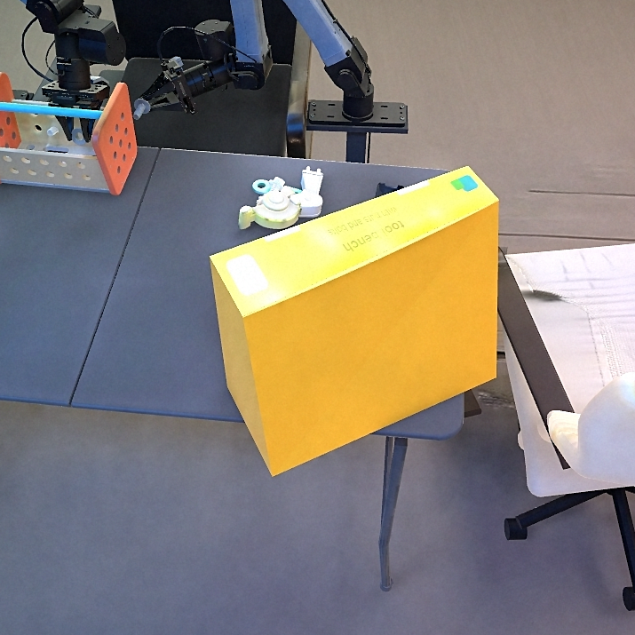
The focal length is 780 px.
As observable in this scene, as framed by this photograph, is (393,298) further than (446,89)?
No

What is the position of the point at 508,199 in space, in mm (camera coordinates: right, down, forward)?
(608, -376, 2478)

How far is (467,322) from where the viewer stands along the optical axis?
1.136 metres

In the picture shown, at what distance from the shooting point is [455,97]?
2806 mm

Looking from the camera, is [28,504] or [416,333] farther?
[28,504]

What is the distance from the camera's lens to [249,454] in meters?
1.918

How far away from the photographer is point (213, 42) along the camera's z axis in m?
1.529

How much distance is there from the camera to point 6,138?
1.492m

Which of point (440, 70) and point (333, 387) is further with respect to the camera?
point (440, 70)

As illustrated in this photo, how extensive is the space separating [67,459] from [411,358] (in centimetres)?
112.1

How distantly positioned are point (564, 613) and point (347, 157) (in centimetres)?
108.9

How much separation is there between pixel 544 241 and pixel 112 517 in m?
1.466

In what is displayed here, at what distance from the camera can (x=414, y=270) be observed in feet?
3.382

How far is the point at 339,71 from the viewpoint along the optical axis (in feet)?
4.954

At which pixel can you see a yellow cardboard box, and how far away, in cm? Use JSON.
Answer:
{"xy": [321, 336], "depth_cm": 100.9}

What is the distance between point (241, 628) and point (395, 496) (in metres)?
0.558

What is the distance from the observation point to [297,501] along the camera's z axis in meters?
1.842

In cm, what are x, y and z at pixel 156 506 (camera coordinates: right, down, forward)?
(-37.7, 44.4, 183.3)
